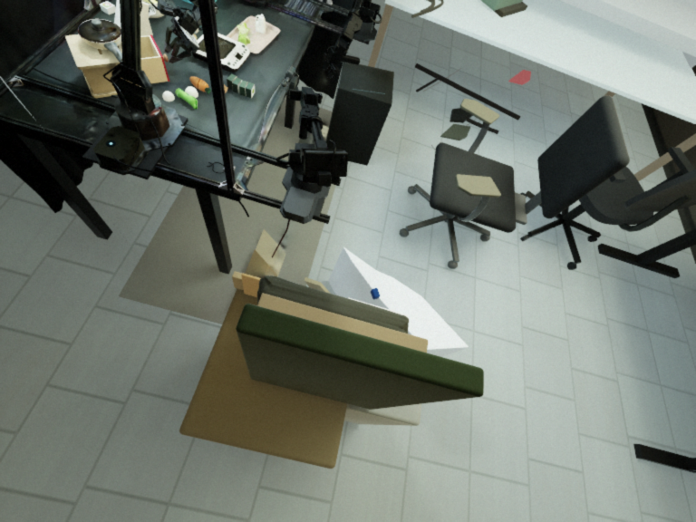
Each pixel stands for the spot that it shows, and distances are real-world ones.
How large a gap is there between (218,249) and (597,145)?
1.687 metres

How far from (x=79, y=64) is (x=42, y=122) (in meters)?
0.208

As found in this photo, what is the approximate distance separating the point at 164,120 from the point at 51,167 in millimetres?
545

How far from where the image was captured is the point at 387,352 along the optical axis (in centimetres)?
44.8

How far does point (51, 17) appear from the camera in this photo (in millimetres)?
1107

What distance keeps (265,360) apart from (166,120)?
87.8cm

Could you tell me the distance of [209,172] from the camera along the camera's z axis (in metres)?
1.051

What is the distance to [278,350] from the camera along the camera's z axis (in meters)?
0.466

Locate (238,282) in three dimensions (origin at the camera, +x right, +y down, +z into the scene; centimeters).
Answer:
(-31.1, 6.1, 93.8)

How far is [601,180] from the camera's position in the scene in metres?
1.355

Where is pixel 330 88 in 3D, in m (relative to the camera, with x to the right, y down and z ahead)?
(-0.109, -1.065, 2.030)

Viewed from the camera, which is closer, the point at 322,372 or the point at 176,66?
the point at 322,372

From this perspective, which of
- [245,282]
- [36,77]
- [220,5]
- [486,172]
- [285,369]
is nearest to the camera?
[285,369]

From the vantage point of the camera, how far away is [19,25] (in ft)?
3.356

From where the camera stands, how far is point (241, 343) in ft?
1.567

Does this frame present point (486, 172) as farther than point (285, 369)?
Yes

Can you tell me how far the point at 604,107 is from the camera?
1418 millimetres
